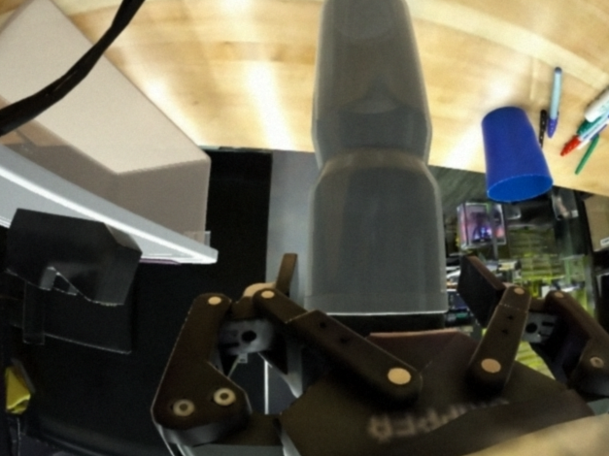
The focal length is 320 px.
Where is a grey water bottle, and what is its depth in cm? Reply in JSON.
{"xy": [355, 263], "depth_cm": 12.8}
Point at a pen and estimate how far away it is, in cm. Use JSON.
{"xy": [556, 81], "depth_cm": 25.6}
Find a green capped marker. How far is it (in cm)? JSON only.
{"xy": [591, 114], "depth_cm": 28.4}
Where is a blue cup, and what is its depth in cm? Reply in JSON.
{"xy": [509, 142], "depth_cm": 30.4}
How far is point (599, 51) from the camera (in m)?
0.208
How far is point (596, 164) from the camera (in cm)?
42.6
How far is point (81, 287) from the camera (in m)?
0.203
